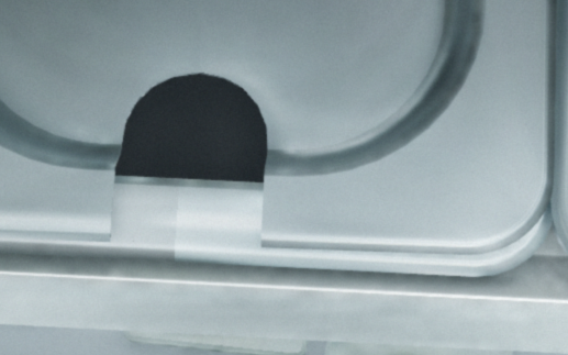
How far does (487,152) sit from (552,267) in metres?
0.019

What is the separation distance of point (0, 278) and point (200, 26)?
0.049m

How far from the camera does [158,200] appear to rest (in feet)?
1.028

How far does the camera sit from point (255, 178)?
377 millimetres

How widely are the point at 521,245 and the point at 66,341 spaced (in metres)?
0.246

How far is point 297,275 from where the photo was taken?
0.311 meters

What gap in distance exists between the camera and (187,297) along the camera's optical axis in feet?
1.027

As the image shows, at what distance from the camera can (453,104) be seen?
314 millimetres

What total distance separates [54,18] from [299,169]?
0.150ft

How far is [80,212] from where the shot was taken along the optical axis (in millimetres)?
311

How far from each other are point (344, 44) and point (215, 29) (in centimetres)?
2.0

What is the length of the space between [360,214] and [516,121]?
27 millimetres

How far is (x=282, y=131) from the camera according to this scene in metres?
0.320

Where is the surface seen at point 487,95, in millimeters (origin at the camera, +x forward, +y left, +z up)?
(315, -30, 12)

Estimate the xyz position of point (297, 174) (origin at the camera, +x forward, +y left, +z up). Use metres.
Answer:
(0.312, -0.002, 0.000)

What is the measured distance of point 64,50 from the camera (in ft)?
1.066

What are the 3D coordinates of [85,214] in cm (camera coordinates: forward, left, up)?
(31.1, 2.9, -0.5)

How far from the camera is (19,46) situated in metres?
0.325
